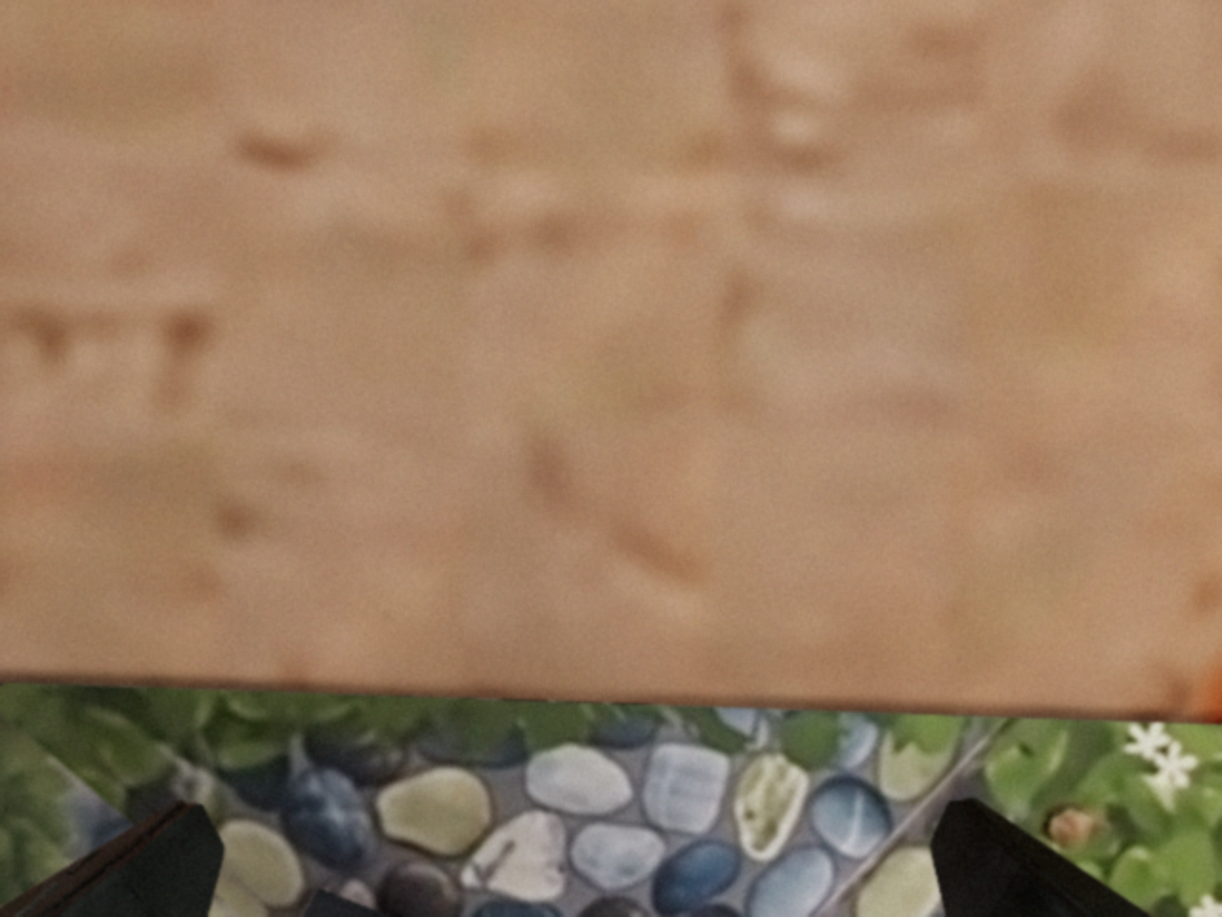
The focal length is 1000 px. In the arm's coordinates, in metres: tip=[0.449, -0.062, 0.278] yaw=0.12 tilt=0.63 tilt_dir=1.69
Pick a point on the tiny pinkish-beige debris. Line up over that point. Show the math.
Tiny pinkish-beige debris: at (1068, 824)
Going straight down, the gripper lands at: (601, 484)
Gap right in the image ≈ 0.207 m
Gap up in the image ≈ -0.152 m
Image right, in the arm's axes = (cos(yaw), sin(yaw)) = (cos(0.12), sin(0.12)) = (0.993, 0.120)
Image up, in the arm's axes = (-sin(yaw), cos(yaw)) = (-0.120, 0.993)
Move = gap right × image right + gap up × image up = 0.207 × (0.993, 0.120) + (-0.152) × (-0.120, 0.993) = (0.224, -0.126) m
Goal = tip + move = (0.449, -0.062) + (0.224, -0.126) = (0.673, -0.188) m
Length of the move = √(0.224² + (-0.126)²) = 0.257 m
Lined up before the move (within 0.02 m)? 0.257 ≥ 0.02, so no
